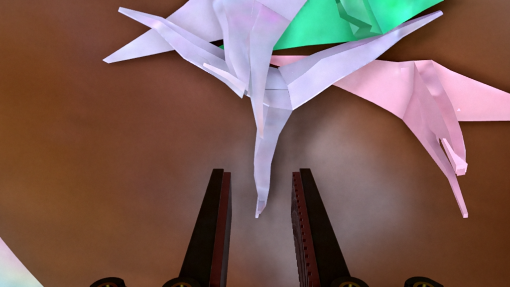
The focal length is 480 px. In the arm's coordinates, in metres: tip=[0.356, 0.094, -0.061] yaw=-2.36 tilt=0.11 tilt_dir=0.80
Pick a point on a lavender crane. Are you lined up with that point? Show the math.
Lavender crane: pixel (312, 68)
Where the gripper would land: (264, 180)
Error right in the image ~ 0.019 m
Error up in the image ~ 0.053 m
Image right, in the arm's axes = (cos(yaw), sin(yaw)) = (cos(-2.36), sin(-2.36)) = (-0.710, -0.704)
Image up, in the arm's axes = (-sin(yaw), cos(yaw)) = (0.704, -0.710)
Move = error right * image right + error up * image up = 0.019 * (-0.710, -0.704) + 0.053 * (0.704, -0.710) = (0.024, -0.051) m
Goal = tip + move = (0.356, 0.094) + (0.024, -0.051) = (0.380, 0.043) m
Distance to move = sqrt(0.024**2 + (-0.051)**2) = 0.056 m
Lined up (within 0.02 m)? 0.056 >= 0.02, so no
